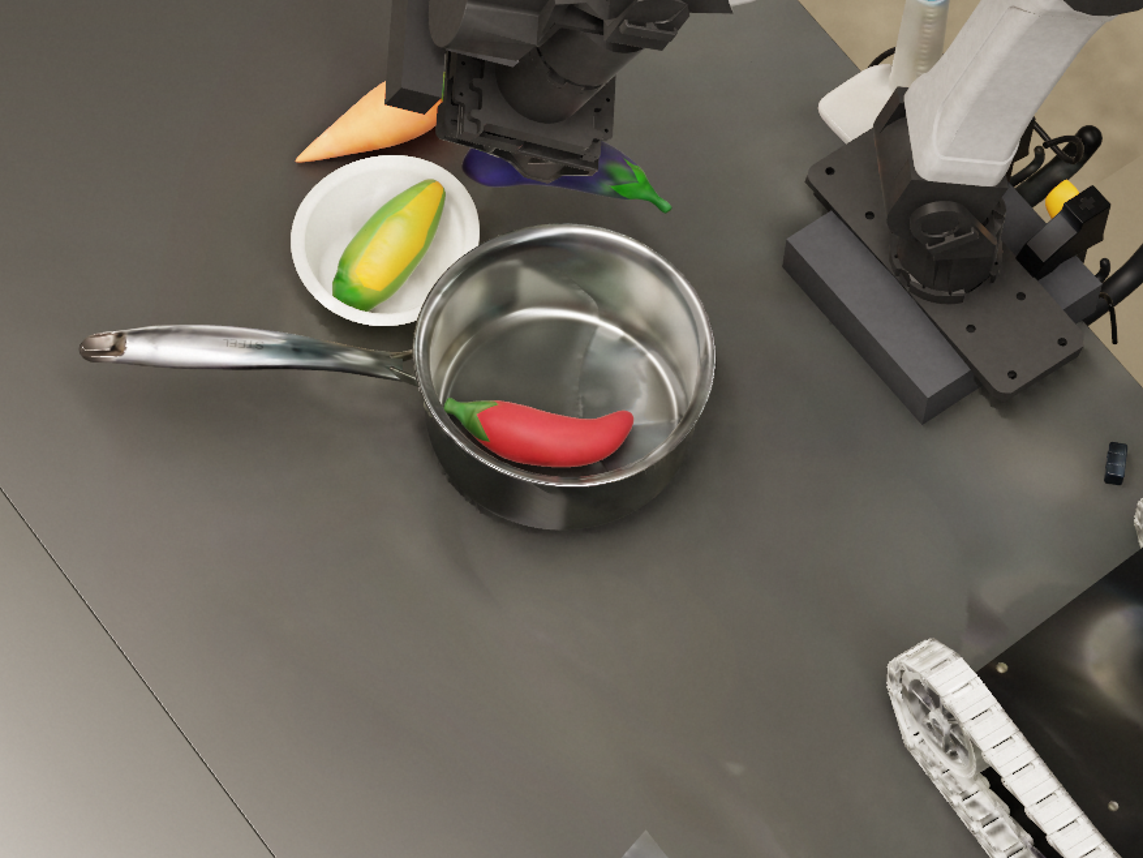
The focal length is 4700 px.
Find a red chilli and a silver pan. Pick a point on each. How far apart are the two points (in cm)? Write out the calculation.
Red chilli: at (581, 440), depth ~ 285.6 cm
Silver pan: at (645, 338), depth ~ 292.2 cm
Difference in the image plane ~ 7.3 cm
Depth difference = 292.2 - 285.6 = 6.6 cm
Distance = sqrt(difference in the image plane**2 + depth difference**2) = sqrt(7.3**2 + 6.6**2) = 9.8 cm
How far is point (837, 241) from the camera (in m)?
2.928
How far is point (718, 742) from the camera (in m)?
2.787
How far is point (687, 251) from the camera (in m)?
2.963
